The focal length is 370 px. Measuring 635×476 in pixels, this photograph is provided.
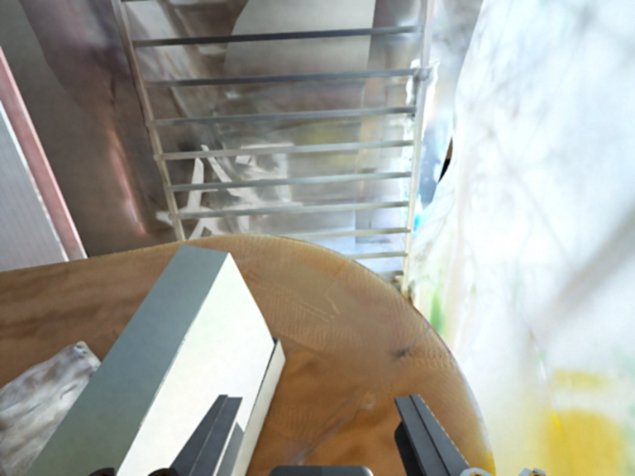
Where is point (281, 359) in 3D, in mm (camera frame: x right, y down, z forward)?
(-60, 202, 612)

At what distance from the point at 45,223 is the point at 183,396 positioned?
3.653 ft

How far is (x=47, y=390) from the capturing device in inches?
22.60

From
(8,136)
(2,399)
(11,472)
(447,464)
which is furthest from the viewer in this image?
(8,136)

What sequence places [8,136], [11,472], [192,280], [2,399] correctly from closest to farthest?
1. [192,280]
2. [11,472]
3. [2,399]
4. [8,136]

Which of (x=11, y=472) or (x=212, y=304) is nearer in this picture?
(x=212, y=304)

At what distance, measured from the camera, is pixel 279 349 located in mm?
593

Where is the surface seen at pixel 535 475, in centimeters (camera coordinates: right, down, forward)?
(7.1, 7.8, 12.1)

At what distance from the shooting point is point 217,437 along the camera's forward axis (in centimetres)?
15.1

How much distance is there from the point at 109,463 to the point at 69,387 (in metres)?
0.376

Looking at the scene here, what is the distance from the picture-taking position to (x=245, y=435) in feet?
1.600

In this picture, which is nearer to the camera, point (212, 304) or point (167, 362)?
point (167, 362)

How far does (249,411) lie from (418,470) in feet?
1.298

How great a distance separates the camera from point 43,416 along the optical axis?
55.7 centimetres

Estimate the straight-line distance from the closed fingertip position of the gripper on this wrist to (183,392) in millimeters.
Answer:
224

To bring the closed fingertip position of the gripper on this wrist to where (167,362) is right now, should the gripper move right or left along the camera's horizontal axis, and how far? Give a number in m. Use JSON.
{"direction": "left", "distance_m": 0.142}

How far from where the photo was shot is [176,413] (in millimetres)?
354

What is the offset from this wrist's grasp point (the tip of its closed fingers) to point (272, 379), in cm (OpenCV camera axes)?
(-7.1, 13.3, 38.2)

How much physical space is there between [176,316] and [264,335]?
17.5 cm

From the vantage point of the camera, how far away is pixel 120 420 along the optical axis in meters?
0.315

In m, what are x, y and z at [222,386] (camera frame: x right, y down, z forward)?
(-0.110, 0.173, 0.432)

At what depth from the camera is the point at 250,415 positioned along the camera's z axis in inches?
19.65

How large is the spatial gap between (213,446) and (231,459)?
2.3cm

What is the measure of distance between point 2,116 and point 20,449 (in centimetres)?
90.4

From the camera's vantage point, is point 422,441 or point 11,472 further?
point 11,472

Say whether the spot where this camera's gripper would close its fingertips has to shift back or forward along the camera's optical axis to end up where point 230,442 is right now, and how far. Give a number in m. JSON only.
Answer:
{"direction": "back", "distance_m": 0.027}

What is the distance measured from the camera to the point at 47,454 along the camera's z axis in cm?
29.7
